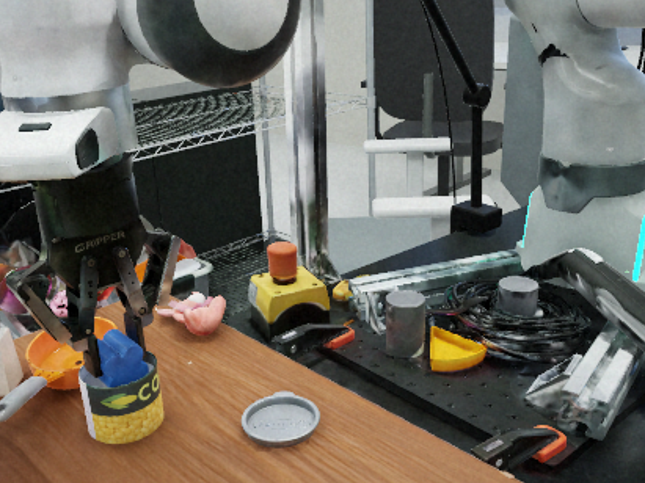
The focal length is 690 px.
The camera is separated from the emergency stop button box seen at <287, 297> by eighty-one centimetres.
Measured in 3D, the distance from the corn can seen at <115, 424> to the emergency stop button box seen at <287, 297> is twenty-nine centimetres.
Relative to the camera, the spot at pixel <327, 366> sits at a depth of seventy-six centimetres.
The scene depth at the spot at pixel <319, 72> is eighty-seven centimetres.
Depth-wise, the grey cylinder seen at <397, 326> exceeds the corn can seen at <115, 424> by eighteen centimetres.
The grey cylinder seen at <397, 326> and the spot at pixel <79, 453> are thirty-four centimetres apart.
Relative to the camera, the spot at pixel <597, 52> sits at a depth of seventy-six centimetres.
The camera's distance to the spot at pixel <606, 361> comes out to sixty-eight centimetres.
